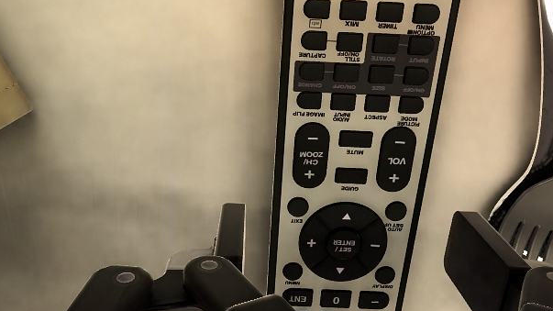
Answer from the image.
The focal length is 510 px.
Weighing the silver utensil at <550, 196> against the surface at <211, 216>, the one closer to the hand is the surface at <211, 216>.
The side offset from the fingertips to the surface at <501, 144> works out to 6 cm to the right.
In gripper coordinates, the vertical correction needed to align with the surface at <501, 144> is 2 cm up.
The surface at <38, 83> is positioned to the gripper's left.
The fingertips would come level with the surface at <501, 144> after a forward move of 2 cm.
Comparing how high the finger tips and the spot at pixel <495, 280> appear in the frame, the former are higher.
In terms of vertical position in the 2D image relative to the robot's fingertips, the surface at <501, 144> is further up.
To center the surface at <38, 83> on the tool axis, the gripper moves 10 cm to the left and 4 cm up.
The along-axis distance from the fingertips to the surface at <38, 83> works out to 2 cm.
